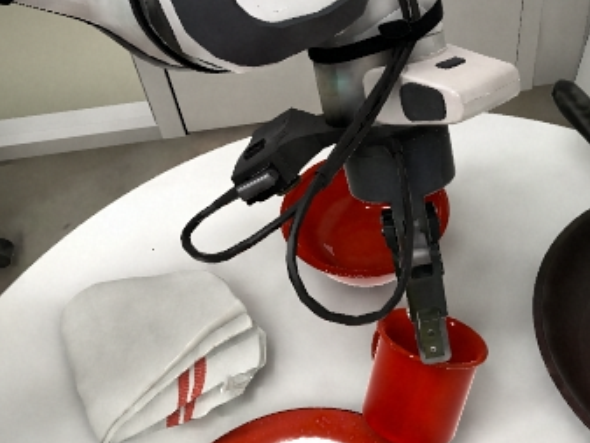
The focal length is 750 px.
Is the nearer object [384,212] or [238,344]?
[384,212]

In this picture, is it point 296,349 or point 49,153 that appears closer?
point 296,349

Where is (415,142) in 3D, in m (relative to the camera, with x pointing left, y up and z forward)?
(-0.076, 0.050, 0.466)

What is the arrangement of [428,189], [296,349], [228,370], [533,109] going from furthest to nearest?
[533,109] → [296,349] → [228,370] → [428,189]

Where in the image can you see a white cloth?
[139,373]

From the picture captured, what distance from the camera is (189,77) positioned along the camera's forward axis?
1903 millimetres

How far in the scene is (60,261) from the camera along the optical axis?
0.815m

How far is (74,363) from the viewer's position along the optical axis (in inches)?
27.92

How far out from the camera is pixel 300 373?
686 millimetres

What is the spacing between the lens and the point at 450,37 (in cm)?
184.9

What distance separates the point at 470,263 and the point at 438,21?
0.343 m

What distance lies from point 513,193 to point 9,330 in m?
0.531

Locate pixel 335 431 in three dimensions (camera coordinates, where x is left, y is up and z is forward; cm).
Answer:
(-3.4, -17.2, 61.3)

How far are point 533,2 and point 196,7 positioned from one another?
1.594 meters

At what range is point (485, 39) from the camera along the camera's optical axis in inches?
73.16

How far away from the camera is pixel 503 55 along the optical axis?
1898mm

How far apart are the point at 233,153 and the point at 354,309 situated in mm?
267

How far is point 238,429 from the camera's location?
625 mm
